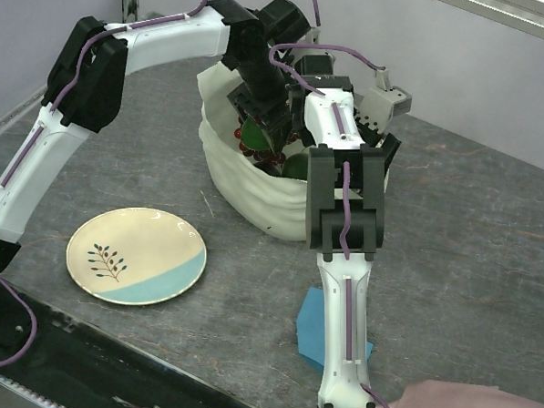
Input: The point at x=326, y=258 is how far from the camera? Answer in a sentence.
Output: The point at x=326, y=258 is at a depth of 1.81 m.
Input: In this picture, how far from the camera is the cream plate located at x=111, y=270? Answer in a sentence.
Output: From the look of it, the cream plate located at x=111, y=270 is 2.20 m from the camera.
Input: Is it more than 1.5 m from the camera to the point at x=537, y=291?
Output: Yes.
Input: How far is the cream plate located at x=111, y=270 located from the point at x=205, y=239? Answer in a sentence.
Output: The distance separating the cream plate located at x=111, y=270 and the point at x=205, y=239 is roughly 0.16 m.
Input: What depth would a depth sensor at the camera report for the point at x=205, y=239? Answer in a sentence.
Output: The distance from the camera to the point at x=205, y=239 is 2.27 m.
